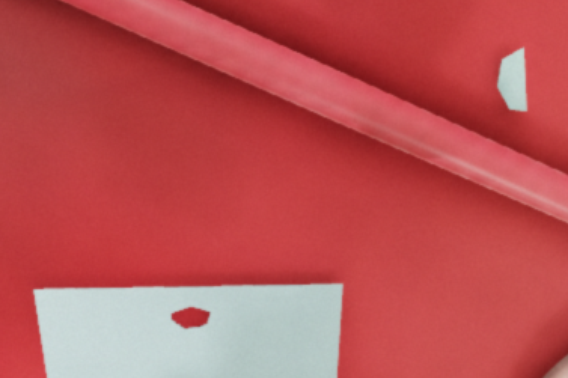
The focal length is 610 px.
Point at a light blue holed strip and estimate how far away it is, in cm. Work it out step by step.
Location: (119, 338)
Edge pixels: (42, 348), (338, 339)
Span in the image = √((338 - 42)² + (348 - 339)²) = 296 px
True span ≈ 6.0 cm
Depth = focal length × true span / span in the image = 610 × 6.0 / 296 = 12.4 cm
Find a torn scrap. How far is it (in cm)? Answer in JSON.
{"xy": [513, 95], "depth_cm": 10.8}
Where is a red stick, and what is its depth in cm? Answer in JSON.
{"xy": [154, 5], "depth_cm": 9.4}
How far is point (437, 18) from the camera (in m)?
0.105
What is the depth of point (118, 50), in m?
0.104
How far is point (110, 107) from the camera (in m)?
0.107
